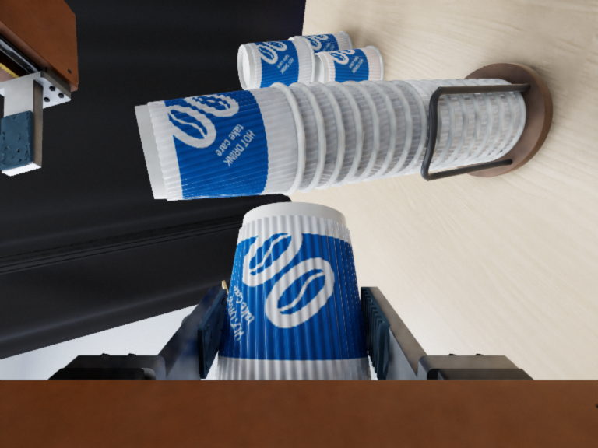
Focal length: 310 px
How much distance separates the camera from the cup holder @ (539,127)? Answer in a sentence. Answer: Looking through the camera, the cup holder @ (539,127) is about 26.9 centimeters away.
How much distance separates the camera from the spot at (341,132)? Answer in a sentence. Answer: Looking through the camera, the spot at (341,132) is about 20.3 centimeters away.
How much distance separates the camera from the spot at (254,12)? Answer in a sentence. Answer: Looking through the camera, the spot at (254,12) is about 143.0 centimeters away.
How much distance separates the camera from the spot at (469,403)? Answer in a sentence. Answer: Looking through the camera, the spot at (469,403) is about 6.9 centimeters away.
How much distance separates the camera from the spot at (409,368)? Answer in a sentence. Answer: Looking through the camera, the spot at (409,368) is about 9.9 centimeters away.
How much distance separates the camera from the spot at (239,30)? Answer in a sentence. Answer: Looking through the camera, the spot at (239,30) is about 146.9 centimeters away.
